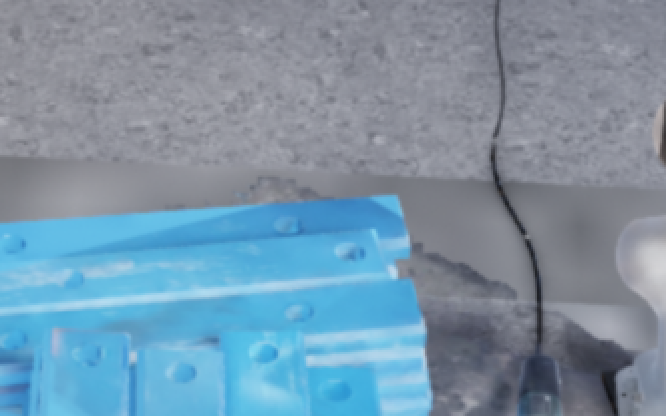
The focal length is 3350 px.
lens-to-long blue plastic bar at (285, 269) distance: 4.58 m
sensor-to-spot at (557, 251) distance: 5.13 m
the spot at (589, 383) camera range: 4.90 m
the spot at (78, 88) depth (from camera): 5.39 m
distance the spot at (589, 383) to the long blue plastic bar at (285, 269): 0.57 m
